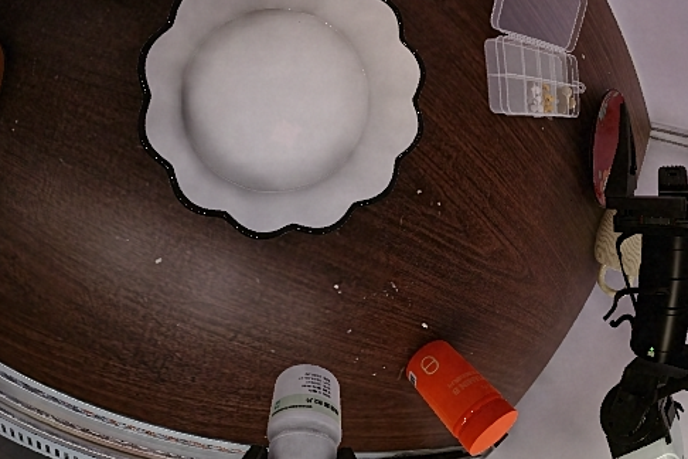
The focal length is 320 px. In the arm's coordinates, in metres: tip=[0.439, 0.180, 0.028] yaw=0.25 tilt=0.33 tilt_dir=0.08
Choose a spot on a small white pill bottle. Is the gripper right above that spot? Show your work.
Small white pill bottle: at (293, 395)
Where the gripper would land: (279, 390)
Offset right in the image ≈ 0.003 m
Offset up in the image ≈ 0.014 m
Image right, in the arm's axes = (cos(yaw), sin(yaw)) = (cos(0.25), sin(0.25)) = (0.969, 0.247)
Image up, in the arm's axes = (-sin(yaw), cos(yaw)) = (-0.247, 0.969)
Move = offset right × image right + offset up × image up = 0.003 × (0.969, 0.247) + 0.014 × (-0.247, 0.969) = (-0.001, 0.014) m
New position = tip + move = (0.439, 0.180) + (-0.001, 0.014) = (0.438, 0.194) m
Length of the move = √((-0.001)² + 0.014²) = 0.014 m
Lined up (within 0.02 m)? 0.014 < 0.02, so yes
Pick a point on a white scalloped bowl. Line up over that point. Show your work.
White scalloped bowl: at (230, 104)
Where the gripper would land: (279, 390)
Offset right in the image ≈ -0.007 m
Offset up in the image ≈ 0.123 m
Image right, in the arm's axes = (cos(yaw), sin(yaw)) = (cos(0.25), sin(0.25)) = (0.969, 0.247)
Image up, in the arm's axes = (-sin(yaw), cos(yaw)) = (-0.247, 0.969)
Move = offset right × image right + offset up × image up = -0.007 × (0.969, 0.247) + 0.123 × (-0.247, 0.969) = (-0.037, 0.117) m
New position = tip + move = (0.439, 0.180) + (-0.037, 0.117) = (0.402, 0.297) m
Length of the move = √((-0.037)² + 0.117²) = 0.123 m
Already lined up (within 0.02 m)? 0.123 ≥ 0.02, so no
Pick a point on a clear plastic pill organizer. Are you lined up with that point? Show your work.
Clear plastic pill organizer: at (558, 13)
Where the gripper would land: (279, 390)
Offset right in the image ≈ 0.266 m
Offset up in the image ≈ 0.240 m
Image right, in the arm's axes = (cos(yaw), sin(yaw)) = (cos(0.25), sin(0.25)) = (0.969, 0.247)
Image up, in the arm's axes = (-sin(yaw), cos(yaw)) = (-0.247, 0.969)
Move = offset right × image right + offset up × image up = 0.266 × (0.969, 0.247) + 0.240 × (-0.247, 0.969) = (0.198, 0.298) m
New position = tip + move = (0.439, 0.180) + (0.198, 0.298) = (0.637, 0.478) m
Length of the move = √(0.198² + 0.298²) = 0.358 m
Lined up (within 0.02 m)? 0.358 ≥ 0.02, so no
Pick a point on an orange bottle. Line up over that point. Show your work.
Orange bottle: at (455, 387)
Where the gripper would land: (279, 390)
Offset right in the image ≈ 0.143 m
Offset up in the image ≈ -0.083 m
Image right, in the arm's axes = (cos(yaw), sin(yaw)) = (cos(0.25), sin(0.25)) = (0.969, 0.247)
Image up, in the arm's axes = (-sin(yaw), cos(yaw)) = (-0.247, 0.969)
Move = offset right × image right + offset up × image up = 0.143 × (0.969, 0.247) + (-0.083) × (-0.247, 0.969) = (0.159, -0.045) m
New position = tip + move = (0.439, 0.180) + (0.159, -0.045) = (0.598, 0.135) m
Length of the move = √(0.159² + (-0.045)²) = 0.165 m
Already lined up (within 0.02 m)? 0.165 ≥ 0.02, so no
